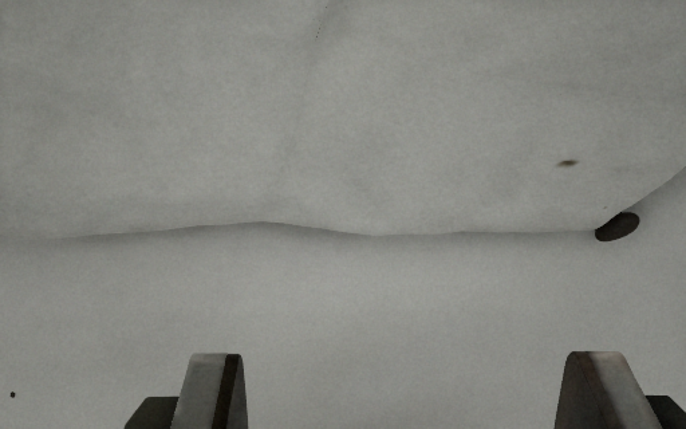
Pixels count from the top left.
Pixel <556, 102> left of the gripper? No.
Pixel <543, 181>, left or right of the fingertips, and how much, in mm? Roughly 35 mm right for pixel <543, 181>.
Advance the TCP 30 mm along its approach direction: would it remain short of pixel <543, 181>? Yes.
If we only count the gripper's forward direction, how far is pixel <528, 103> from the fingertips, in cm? 6.2 cm in the pointing direction.
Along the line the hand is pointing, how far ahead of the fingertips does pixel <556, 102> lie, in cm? Approx. 6.2 cm.
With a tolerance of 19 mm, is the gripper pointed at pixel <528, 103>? No.
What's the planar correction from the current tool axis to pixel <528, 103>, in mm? You'd move 28 mm right and 21 mm up.
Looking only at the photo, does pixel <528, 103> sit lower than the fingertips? No.
